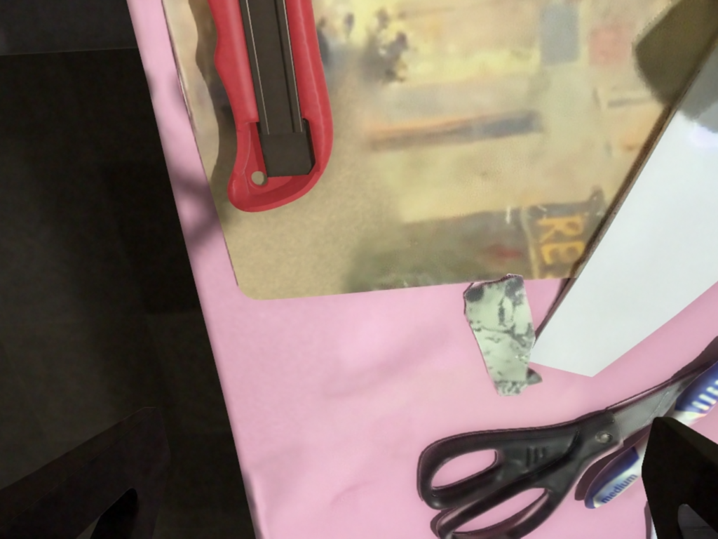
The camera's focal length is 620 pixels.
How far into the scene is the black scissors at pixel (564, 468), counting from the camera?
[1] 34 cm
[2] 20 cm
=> [1] 34 cm
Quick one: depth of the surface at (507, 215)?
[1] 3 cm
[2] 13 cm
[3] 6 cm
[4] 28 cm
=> [4] 28 cm
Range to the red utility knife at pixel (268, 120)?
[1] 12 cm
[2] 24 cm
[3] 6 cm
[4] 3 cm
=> [2] 24 cm
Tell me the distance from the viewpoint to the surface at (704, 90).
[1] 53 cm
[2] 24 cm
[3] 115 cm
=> [2] 24 cm
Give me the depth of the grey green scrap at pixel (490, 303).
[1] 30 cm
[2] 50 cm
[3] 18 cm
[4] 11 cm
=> [1] 30 cm
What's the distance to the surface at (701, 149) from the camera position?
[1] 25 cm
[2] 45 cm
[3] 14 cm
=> [1] 25 cm
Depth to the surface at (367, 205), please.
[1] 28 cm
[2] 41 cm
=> [1] 28 cm
